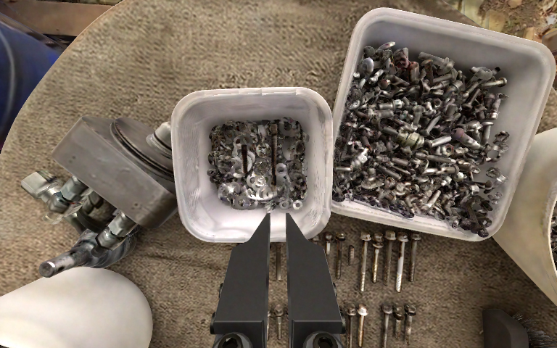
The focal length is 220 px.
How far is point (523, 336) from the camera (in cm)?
19.1
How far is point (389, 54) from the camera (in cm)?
15.7
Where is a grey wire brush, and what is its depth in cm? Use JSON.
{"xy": [494, 322], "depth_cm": 20.8}
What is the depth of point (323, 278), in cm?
6.6
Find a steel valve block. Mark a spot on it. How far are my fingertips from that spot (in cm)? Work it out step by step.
Where the fingertips would meet: pixel (278, 217), depth ≈ 11.5 cm
Steel valve block: pixel (126, 199), depth ≈ 14.1 cm
Ahead = object depth − fingertip depth = 14.1 − 11.5 = 2.6 cm
Right of the fingertips ≈ -9.7 cm
Down from the fingertips ≈ -0.6 cm
Total distance = √(ahead² + right² + down²) = √(2.6² + (-9.7)² + (-0.6)²) = 10.1 cm
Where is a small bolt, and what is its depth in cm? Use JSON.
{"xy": [433, 143], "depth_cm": 17.2}
